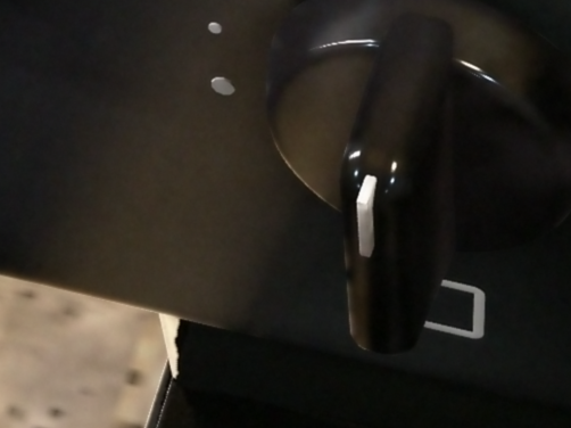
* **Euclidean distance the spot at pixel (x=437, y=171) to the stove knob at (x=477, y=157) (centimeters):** 0.8
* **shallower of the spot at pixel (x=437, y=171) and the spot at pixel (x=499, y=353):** spot at pixel (x=437, y=171)
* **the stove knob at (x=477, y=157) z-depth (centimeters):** 41.2
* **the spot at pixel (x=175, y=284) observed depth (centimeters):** 48.9
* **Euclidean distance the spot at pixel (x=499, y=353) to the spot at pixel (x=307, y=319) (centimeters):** 3.0
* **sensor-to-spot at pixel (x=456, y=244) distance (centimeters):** 43.1
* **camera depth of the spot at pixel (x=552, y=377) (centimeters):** 47.9
